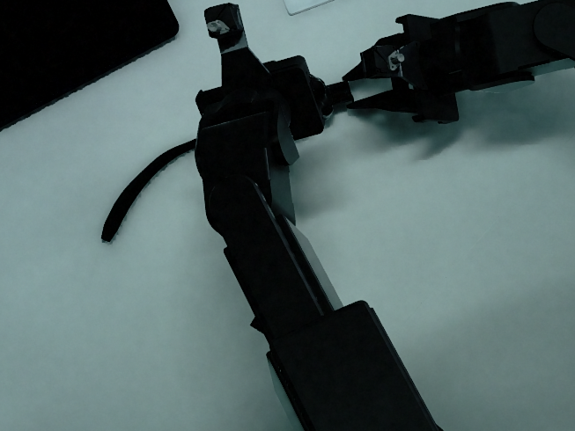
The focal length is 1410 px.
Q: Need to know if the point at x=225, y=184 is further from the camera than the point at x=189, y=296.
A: No
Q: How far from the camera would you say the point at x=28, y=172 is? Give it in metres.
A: 1.42
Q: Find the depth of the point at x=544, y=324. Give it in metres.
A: 1.35
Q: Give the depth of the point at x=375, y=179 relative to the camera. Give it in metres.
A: 1.39
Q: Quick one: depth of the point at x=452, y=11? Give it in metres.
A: 1.43
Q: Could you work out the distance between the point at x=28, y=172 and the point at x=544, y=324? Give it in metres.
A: 0.53
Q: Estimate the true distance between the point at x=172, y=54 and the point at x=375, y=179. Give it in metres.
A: 0.25
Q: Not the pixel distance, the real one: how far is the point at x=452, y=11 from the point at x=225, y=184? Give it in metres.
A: 0.42
